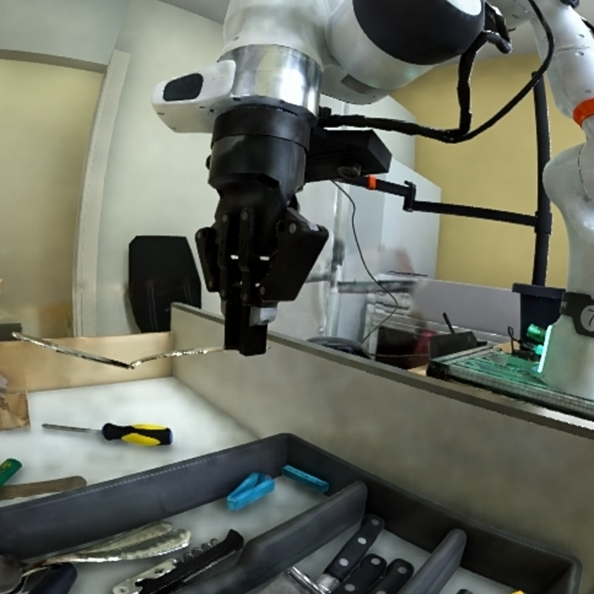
Prompt: Find the depth of the silver spreader knife located at (70,352). Use cm.
Response: 17.0cm

Prompt: Is the spot at pixel (203,459) less than 60cm from the camera?
Response: Yep

Prompt: Given the spot at pixel (54,439) and the spot at pixel (144,489), return the one farther from the camera.
Response: The spot at pixel (54,439)

Prompt: the depth at the spot at pixel (376,293)? Use cm.
Response: 178.6cm

Prompt: Please identify which of the spot at pixel (533,358) and the spot at pixel (125,112) is nearest the camera.
Response: The spot at pixel (533,358)

Prompt: Along the viewing direction, how far away is the spot at pixel (593,546)? Use cm.
Response: 16.4cm

Prompt: What's the straight distance from the spot at pixel (593,546) over to the silver spreader knife located at (70,352)? Use cm.
Response: 40.3cm

Prompt: How far off is the spot at pixel (533,358) from the spot at pixel (144,489)? Use cm.
Response: 66.5cm

